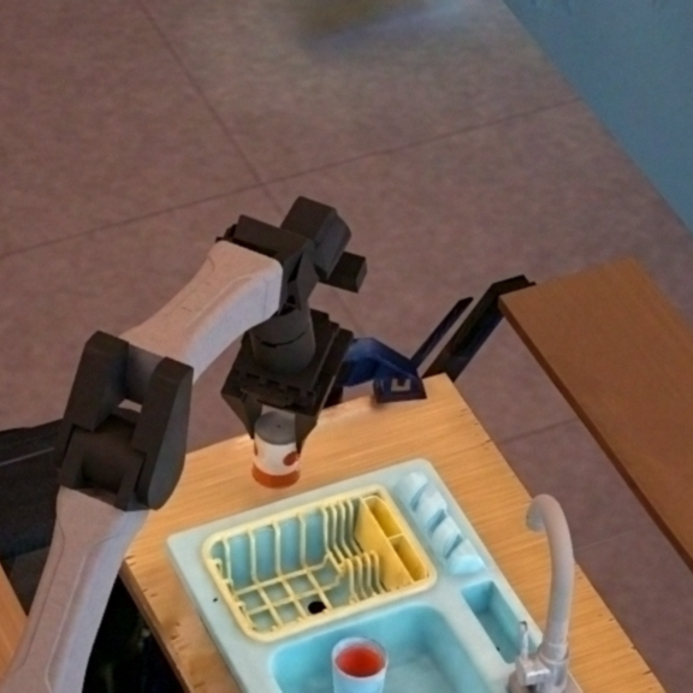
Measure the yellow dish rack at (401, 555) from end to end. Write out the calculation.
True span ≈ 18.9 cm
Edge pixels: (220, 595), (412, 530)
Span in the image = √((412 - 220)² + (595 - 530)²) = 203 px
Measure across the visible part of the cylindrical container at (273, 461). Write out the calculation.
True span ≈ 4.5 cm
Edge pixels: (252, 460), (300, 464)
Span in the image = √((300 - 252)² + (464 - 460)²) = 48 px
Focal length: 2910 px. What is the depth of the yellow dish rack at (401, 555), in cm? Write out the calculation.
Distance from the camera = focal length · true span / span in the image = 2910 · 18.9 / 203 = 270.9 cm
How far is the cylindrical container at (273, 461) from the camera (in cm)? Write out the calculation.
Distance from the camera = focal length · true span / span in the image = 2910 · 4.5 / 48 = 272.8 cm
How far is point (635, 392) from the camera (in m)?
2.78
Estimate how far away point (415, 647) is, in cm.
260.4
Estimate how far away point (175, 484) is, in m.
2.40
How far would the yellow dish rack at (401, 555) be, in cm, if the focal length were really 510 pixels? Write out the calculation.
Distance from the camera = focal length · true span / span in the image = 510 · 18.9 / 203 = 47.5 cm
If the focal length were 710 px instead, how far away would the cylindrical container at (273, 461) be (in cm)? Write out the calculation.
Distance from the camera = focal length · true span / span in the image = 710 · 4.5 / 48 = 66.6 cm
